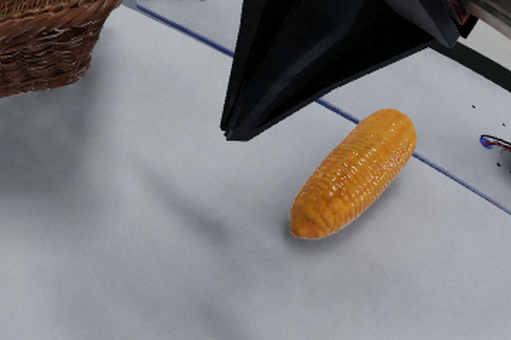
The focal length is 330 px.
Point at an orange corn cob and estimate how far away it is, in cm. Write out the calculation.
Pixel: (355, 161)
Edges: (328, 155), (375, 200)
Size in pixels = √((375 − 328)² + (200 − 155)²) = 65 px
Actual size ≈ 4.3 cm
Distance from the camera = focal length × actual size / size in pixels = 330 × 4.3 / 65 = 21.8 cm
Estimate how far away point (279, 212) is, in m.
0.219
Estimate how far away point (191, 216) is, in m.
0.207
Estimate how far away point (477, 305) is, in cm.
17.4
